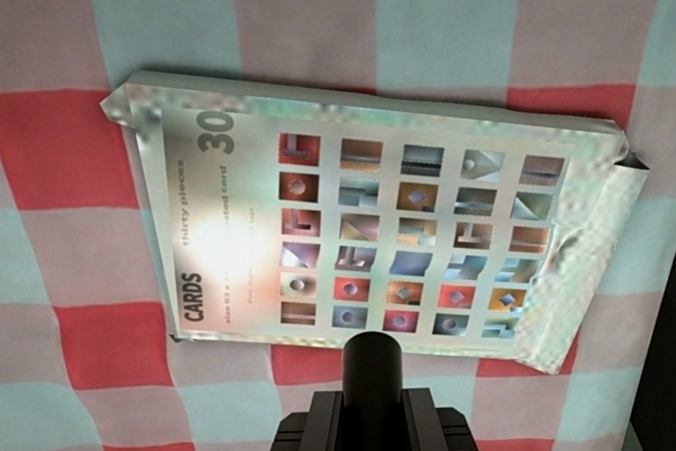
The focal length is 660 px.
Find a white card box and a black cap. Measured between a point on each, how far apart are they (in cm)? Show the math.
White card box: pixel (400, 190), depth ≈ 21.0 cm
Black cap: pixel (380, 449), depth ≈ 14.3 cm
Difference across the image ≈ 6.4 cm
Depth difference = 21.0 − 14.3 = 6.7 cm
Straight-line distance = √(difference across the image² + depth difference²) = √(6.4² + 6.7²) = 9.3 cm
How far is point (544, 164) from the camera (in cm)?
20.6
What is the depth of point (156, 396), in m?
0.275
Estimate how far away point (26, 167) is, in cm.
21.5
